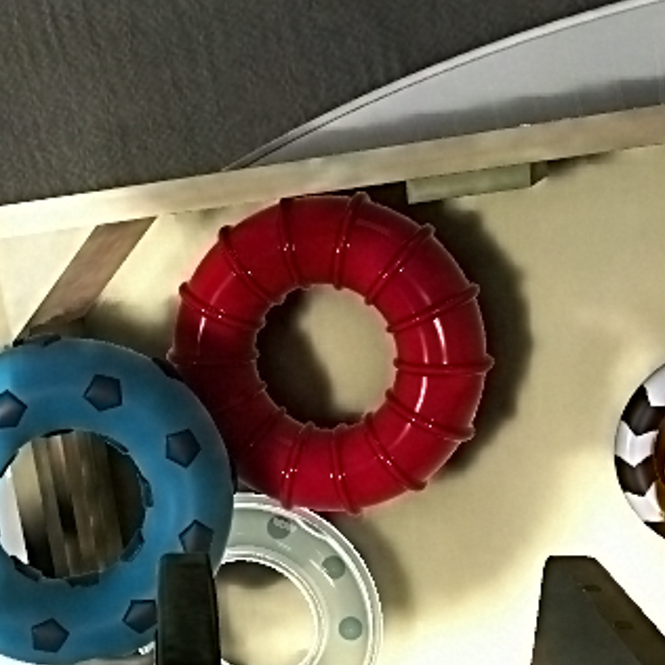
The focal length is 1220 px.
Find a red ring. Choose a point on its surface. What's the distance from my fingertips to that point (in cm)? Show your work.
Where the fingertips would meet: at (369, 609), depth ≈ 17.2 cm
Red ring: at (226, 327), depth ≈ 35.5 cm
Forward = object depth - fingertip depth = 35.5 - 17.2 = 18.3 cm
Right of the fingertips ≈ -1.3 cm
Down from the fingertips ≈ -6.7 cm
Straight-line distance = √(forward² + right² + down²) = √(18.3² + (-1.3)² + (-6.7)²) = 19.5 cm
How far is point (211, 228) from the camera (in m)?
0.373
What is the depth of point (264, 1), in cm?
136.7
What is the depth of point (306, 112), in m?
1.387
